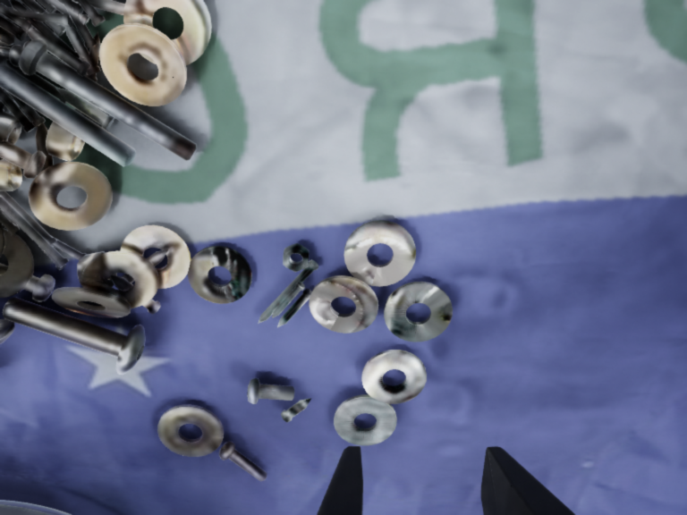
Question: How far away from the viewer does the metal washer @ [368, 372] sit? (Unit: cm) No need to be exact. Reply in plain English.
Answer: Looking through the camera, the metal washer @ [368, 372] is about 15 cm away.

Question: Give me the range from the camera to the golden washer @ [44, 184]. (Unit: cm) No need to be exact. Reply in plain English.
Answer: The golden washer @ [44, 184] lies at roughly 12 cm from the camera.

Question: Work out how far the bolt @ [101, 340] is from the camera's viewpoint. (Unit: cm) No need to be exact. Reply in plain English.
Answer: Looking through the camera, the bolt @ [101, 340] is about 14 cm away.

